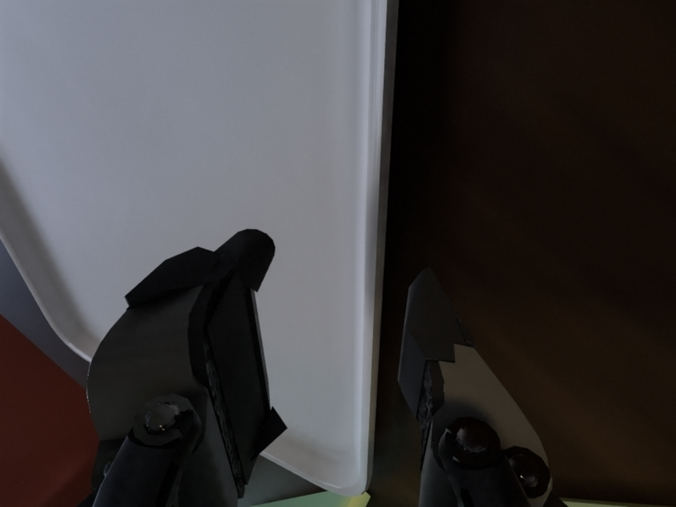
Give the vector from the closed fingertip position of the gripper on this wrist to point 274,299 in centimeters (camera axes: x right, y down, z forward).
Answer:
(-2.6, 0.7, 6.0)

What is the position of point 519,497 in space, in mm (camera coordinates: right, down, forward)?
(26, 35, 70)

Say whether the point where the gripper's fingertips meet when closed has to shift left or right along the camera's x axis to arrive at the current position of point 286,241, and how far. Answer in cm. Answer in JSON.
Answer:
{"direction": "left", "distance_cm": 1.8}

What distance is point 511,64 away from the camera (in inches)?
4.07

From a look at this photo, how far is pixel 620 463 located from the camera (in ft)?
0.506

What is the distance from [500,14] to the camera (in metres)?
0.099

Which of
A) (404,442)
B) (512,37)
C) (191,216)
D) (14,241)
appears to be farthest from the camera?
(14,241)

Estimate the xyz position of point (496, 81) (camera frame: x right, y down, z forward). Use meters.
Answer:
(0.035, -0.038, 0.107)

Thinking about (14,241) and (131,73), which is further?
(14,241)

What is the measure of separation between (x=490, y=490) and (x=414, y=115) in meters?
0.085

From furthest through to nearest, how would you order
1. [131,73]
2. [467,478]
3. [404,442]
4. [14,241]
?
1. [14,241]
2. [404,442]
3. [131,73]
4. [467,478]

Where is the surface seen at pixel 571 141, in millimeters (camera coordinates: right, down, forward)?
(51, -24, 106)

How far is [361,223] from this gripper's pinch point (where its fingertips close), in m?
0.022

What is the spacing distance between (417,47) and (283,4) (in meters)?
0.035

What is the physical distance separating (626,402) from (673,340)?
27mm

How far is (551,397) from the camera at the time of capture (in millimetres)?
152

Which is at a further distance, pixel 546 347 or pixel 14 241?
pixel 14 241

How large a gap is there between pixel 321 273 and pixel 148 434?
100mm

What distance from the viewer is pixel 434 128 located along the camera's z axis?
0.120 m

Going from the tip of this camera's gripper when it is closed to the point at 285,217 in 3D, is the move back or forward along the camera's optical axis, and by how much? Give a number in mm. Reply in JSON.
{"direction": "forward", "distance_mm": 30}

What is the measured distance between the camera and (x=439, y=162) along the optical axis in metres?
0.125

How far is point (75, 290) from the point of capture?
28.2cm

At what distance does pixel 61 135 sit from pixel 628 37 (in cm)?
19.8

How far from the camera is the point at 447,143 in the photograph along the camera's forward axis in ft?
0.396

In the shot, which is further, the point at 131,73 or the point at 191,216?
the point at 191,216

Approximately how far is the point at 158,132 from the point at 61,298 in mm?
175

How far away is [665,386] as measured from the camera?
130 millimetres
